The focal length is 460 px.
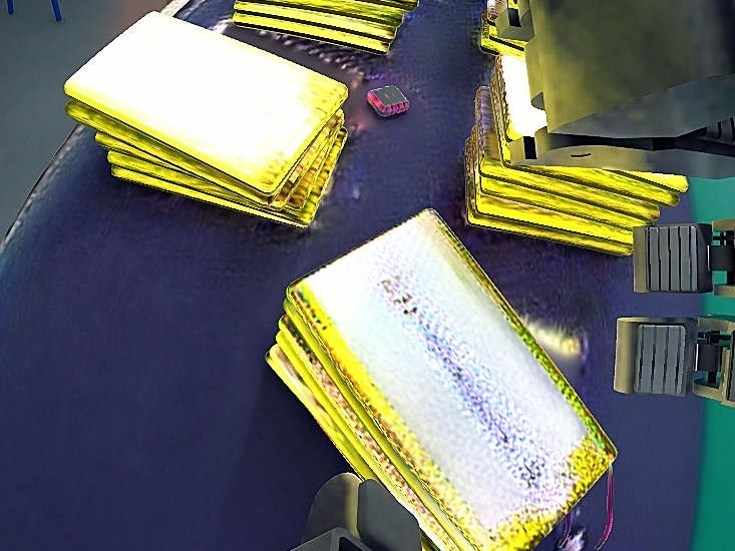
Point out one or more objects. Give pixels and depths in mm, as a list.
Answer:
- battery [409,328]: 137 mm

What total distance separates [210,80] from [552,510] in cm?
19.7

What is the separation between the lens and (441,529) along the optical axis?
0.135 m

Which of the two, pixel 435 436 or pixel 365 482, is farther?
pixel 435 436

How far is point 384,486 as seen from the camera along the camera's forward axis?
160 mm

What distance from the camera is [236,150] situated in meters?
0.153

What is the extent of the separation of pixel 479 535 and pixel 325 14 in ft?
0.969

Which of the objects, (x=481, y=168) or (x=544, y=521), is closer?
(x=544, y=521)

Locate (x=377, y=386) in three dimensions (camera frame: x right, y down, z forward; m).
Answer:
(0.003, 0.032, 0.128)

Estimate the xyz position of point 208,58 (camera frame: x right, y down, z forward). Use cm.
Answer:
(-6.8, -9.0, 17.0)

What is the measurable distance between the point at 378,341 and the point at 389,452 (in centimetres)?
3.5

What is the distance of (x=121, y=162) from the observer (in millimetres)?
199

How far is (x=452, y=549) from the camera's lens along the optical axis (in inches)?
5.24

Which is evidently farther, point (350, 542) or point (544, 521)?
point (544, 521)

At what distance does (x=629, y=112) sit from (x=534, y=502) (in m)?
0.121

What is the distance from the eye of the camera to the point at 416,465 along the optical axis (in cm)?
12.1

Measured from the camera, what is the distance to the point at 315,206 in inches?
8.11

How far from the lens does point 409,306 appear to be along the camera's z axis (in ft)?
0.461
